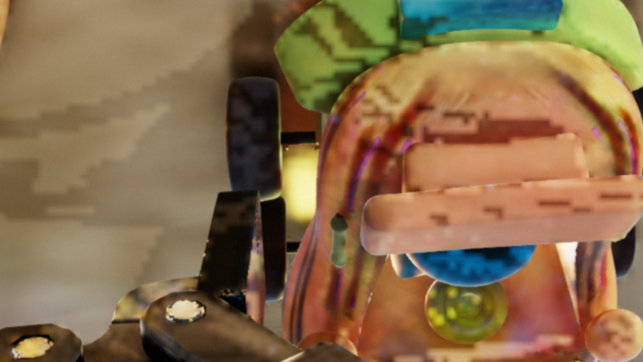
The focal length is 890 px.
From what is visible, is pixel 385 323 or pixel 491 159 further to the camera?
pixel 385 323

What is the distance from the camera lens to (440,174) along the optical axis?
154 millimetres

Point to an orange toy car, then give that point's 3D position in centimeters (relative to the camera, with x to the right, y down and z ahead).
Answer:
(487, 139), at (2.9, -0.7, 15.6)

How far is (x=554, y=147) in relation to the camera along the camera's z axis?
0.511ft

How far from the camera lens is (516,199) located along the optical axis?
147 mm

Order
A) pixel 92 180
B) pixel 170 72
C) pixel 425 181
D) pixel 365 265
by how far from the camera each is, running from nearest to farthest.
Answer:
pixel 425 181
pixel 365 265
pixel 170 72
pixel 92 180

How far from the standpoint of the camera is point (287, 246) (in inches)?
9.25

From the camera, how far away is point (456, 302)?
7.69 inches

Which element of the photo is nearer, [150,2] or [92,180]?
[150,2]

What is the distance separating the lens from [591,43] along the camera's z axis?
169 mm

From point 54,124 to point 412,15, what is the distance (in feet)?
0.328

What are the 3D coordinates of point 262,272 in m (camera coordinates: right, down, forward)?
(-0.010, 0.016, 0.157)

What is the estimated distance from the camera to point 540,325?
0.654 ft

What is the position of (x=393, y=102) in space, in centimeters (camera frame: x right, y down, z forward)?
(1.3, -1.4, 15.9)

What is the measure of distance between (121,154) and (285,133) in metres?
0.050

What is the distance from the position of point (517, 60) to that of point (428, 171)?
0.088 feet

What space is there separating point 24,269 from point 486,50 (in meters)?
0.164

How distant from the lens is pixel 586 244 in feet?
0.586
